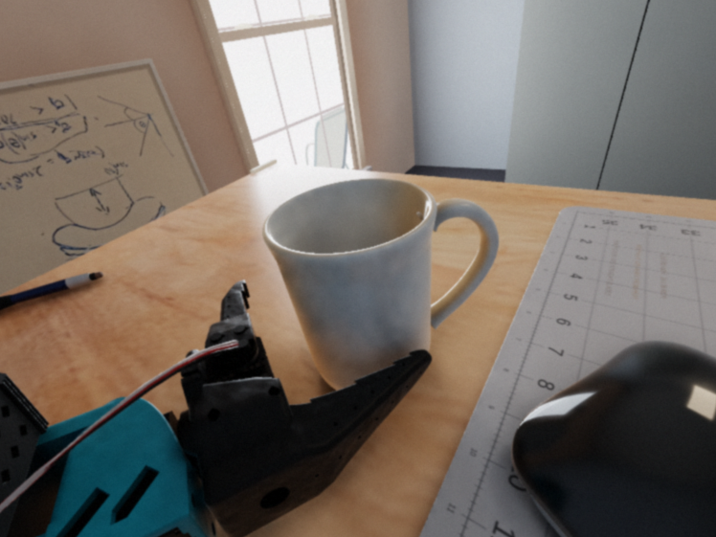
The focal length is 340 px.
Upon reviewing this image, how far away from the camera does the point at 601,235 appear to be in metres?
0.27

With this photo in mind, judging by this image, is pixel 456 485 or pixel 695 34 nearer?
pixel 456 485

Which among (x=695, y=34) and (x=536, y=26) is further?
(x=536, y=26)

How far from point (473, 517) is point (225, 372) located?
11.3cm

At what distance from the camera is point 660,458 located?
0.11 metres

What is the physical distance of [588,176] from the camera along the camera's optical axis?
5.609 feet

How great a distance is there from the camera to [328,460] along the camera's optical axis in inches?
4.55

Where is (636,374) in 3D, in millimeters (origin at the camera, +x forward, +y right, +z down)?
(133, 109, 42)

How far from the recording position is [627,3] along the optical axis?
132.5cm

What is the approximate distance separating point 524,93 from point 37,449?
6.672 ft

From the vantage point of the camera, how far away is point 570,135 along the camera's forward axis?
5.433 ft

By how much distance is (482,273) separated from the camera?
17.9 cm

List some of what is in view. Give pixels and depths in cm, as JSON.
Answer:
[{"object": "mug", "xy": [334, 282], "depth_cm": 13.2}]

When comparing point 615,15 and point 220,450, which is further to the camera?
point 615,15

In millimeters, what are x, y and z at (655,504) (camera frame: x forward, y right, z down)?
(105, 93, 74)

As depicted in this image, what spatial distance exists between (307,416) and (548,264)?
214mm

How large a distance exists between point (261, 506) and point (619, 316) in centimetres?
21.5

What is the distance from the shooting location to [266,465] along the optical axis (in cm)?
10.5
